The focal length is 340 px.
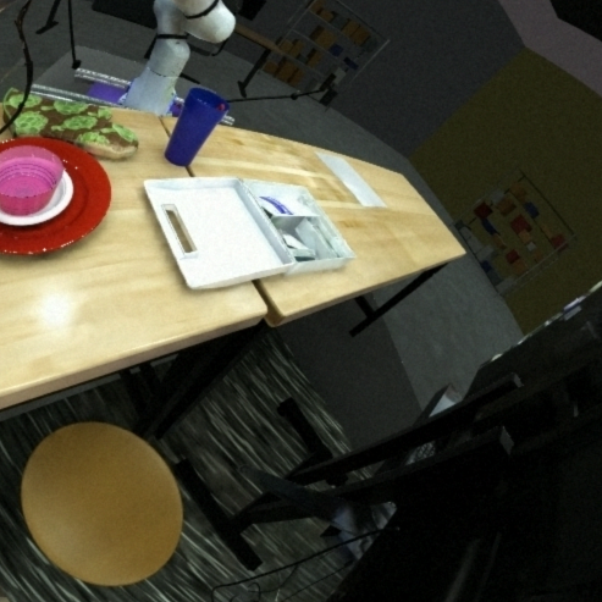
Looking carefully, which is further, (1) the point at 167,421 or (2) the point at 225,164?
(1) the point at 167,421

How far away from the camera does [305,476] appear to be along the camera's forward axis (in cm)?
119.2

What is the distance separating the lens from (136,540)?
1.511 feet

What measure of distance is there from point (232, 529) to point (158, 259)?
1007 mm

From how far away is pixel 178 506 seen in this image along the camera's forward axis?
55.1 centimetres

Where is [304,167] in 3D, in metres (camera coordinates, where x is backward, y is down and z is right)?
(-0.995, -0.413, 0.007)

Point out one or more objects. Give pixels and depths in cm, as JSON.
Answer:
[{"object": "pink bowl", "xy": [39, 174], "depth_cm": 38.6}, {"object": "blue plastic cup", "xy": [192, 138], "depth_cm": 57.5}, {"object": "stool", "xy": [101, 475], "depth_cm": 50.0}, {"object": "white open box", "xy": [216, 236], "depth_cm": 56.4}]

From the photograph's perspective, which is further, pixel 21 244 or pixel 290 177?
pixel 290 177

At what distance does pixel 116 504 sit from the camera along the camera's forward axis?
483 mm

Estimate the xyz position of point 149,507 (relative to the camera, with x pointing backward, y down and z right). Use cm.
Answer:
(-51.7, 38.7, -29.6)

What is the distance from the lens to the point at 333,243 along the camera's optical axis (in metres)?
0.728

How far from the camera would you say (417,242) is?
4.015ft

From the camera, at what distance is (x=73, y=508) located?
0.429m

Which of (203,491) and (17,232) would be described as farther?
(203,491)

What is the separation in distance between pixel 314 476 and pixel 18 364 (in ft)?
3.703

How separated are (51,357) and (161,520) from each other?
41.4cm

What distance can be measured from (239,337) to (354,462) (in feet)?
2.138

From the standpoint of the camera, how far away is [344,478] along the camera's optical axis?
1399mm
